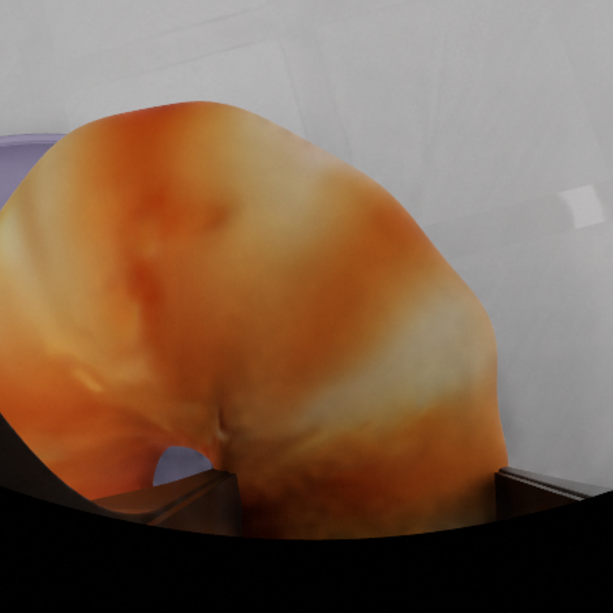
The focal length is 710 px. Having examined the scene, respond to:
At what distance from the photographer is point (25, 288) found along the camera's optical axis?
106mm

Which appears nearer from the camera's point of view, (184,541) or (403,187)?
(184,541)

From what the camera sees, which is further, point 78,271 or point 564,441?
point 564,441

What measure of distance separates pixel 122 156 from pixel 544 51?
0.556 ft

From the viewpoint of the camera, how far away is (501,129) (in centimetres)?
22.2

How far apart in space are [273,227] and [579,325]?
140mm

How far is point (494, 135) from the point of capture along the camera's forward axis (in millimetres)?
222

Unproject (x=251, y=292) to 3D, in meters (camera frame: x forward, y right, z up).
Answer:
(0.102, -0.008, 0.002)

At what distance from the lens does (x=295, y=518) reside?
0.11m

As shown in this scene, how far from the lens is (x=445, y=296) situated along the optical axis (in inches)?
4.27

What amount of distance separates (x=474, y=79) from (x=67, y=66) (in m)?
0.14

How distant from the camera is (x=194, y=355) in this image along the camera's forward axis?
0.334 feet

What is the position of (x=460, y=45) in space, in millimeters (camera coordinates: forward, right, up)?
(226, 50, 85)

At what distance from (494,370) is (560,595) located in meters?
0.10

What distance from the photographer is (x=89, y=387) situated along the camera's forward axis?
0.10 m

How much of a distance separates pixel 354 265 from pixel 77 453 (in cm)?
5.0

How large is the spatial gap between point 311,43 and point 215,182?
0.15m

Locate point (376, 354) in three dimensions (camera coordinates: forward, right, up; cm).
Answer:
(10.1, 1.0, -0.7)

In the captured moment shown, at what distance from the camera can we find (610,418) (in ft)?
0.69

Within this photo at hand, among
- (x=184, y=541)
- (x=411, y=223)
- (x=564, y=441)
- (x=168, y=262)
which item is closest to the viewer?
(x=184, y=541)

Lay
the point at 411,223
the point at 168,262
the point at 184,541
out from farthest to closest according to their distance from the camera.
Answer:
the point at 411,223 > the point at 168,262 > the point at 184,541

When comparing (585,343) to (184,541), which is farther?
(585,343)

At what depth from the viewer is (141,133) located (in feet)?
0.35
